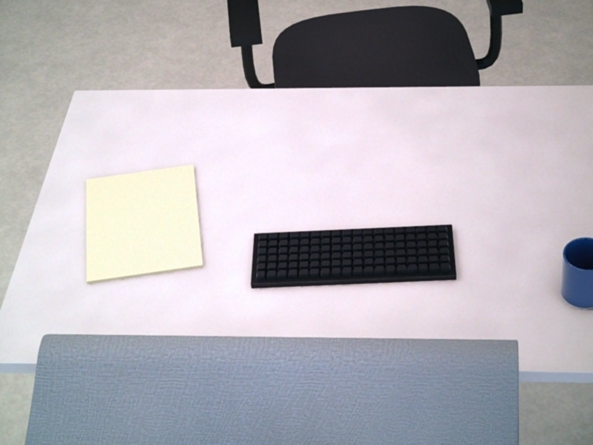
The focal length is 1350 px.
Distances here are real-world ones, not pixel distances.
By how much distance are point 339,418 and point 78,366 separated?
419mm

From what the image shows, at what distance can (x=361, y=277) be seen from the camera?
2.36 metres

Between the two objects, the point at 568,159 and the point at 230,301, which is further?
the point at 568,159

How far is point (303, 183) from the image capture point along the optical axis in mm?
2576

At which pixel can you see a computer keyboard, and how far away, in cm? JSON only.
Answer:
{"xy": [287, 256], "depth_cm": 241.1}

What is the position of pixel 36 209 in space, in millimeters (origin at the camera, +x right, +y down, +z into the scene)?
(-496, -25, 2587)

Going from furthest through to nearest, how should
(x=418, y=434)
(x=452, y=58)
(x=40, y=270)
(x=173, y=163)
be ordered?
(x=452, y=58) → (x=173, y=163) → (x=40, y=270) → (x=418, y=434)

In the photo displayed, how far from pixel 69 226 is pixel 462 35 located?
1197mm

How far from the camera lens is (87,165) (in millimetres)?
2669

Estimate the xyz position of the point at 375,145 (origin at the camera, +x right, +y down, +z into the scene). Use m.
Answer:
(0.154, -0.151, 2.639)

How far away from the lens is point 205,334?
7.597 ft

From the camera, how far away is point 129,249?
2474 millimetres

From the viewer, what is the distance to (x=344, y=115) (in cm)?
271.4

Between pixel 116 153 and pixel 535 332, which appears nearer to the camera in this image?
pixel 535 332

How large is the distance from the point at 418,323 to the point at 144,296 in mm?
488

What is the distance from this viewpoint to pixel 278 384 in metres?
2.08

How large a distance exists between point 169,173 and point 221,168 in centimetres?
10.1

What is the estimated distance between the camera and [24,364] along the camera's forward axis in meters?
2.31
